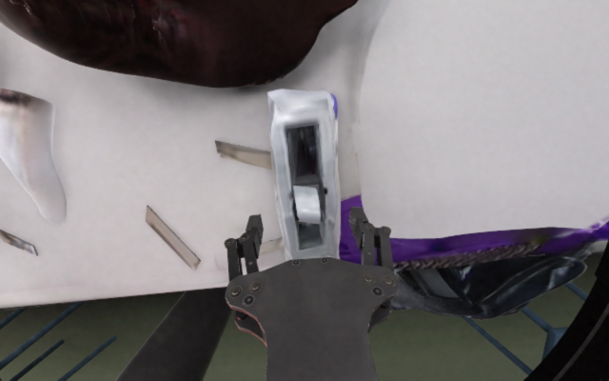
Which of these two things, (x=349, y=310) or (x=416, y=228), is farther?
(x=416, y=228)

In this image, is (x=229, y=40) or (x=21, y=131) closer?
(x=229, y=40)

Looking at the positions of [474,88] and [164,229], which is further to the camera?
[164,229]

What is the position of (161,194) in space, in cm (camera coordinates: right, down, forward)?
(-19.4, 0.6, 29.4)

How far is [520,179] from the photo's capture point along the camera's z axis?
282 mm

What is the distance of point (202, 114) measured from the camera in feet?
0.877

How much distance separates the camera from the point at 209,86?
0.749 feet

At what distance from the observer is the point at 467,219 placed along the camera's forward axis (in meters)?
0.297

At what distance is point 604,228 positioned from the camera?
0.297 m

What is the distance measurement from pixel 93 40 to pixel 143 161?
0.537ft

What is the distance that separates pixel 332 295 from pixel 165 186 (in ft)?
0.913

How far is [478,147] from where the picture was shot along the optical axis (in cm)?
27.3

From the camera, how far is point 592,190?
0.933 feet

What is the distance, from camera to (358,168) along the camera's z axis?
0.281 meters

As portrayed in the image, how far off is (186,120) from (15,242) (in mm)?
317

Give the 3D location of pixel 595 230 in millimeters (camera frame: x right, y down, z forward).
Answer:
(400, 56, 298)

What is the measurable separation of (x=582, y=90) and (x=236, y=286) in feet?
1.389
